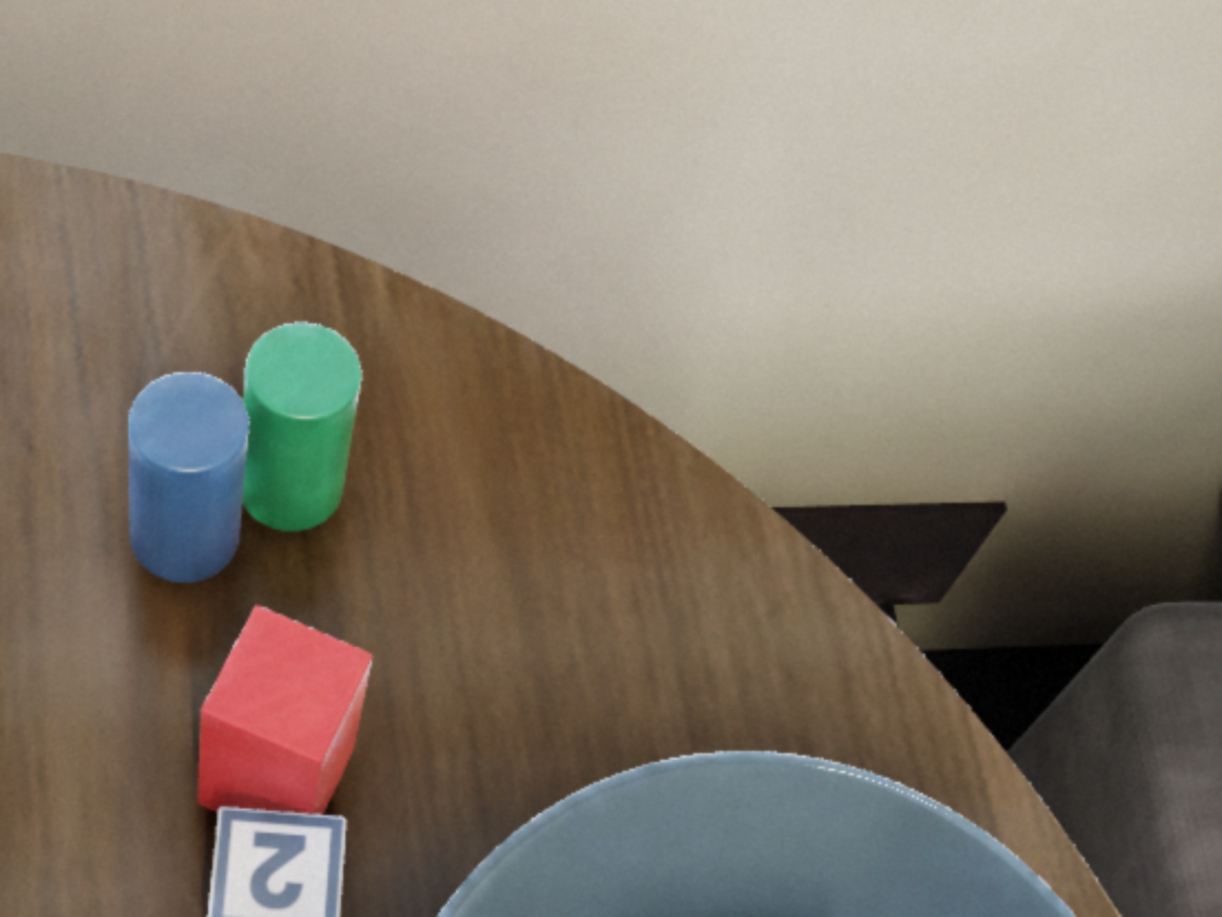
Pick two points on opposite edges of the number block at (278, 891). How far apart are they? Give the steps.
Actual size ~ 3.0 cm
Edge pixels: (210, 886), (340, 897)
Apparent size = sqrt((340 - 210)**2 + (897 - 886)**2) = 130 px
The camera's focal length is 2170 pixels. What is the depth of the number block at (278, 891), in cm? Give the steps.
Distance from the camera = focal length * actual size / apparent size = 2170 * 3.0 / 130 = 50.1 cm
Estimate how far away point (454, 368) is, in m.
0.604
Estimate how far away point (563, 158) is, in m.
1.229
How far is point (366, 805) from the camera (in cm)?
54.0
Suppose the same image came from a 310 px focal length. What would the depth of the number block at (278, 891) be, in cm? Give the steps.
Distance from the camera = focal length * actual size / apparent size = 310 * 3.0 / 130 = 7.2 cm
